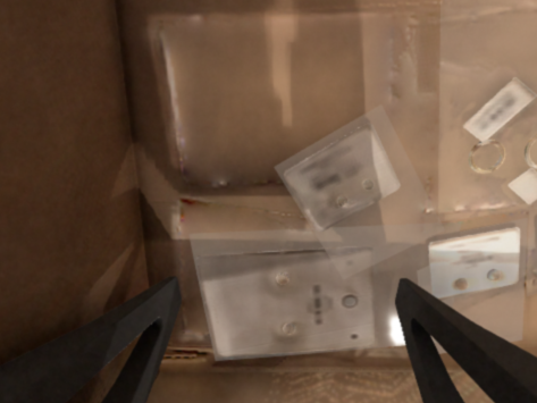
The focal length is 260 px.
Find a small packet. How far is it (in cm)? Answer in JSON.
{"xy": [343, 198], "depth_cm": 10.3}
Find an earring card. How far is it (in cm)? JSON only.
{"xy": [260, 301], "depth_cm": 11.8}
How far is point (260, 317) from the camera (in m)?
0.120
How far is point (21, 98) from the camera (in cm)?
5.9
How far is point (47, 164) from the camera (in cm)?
6.5
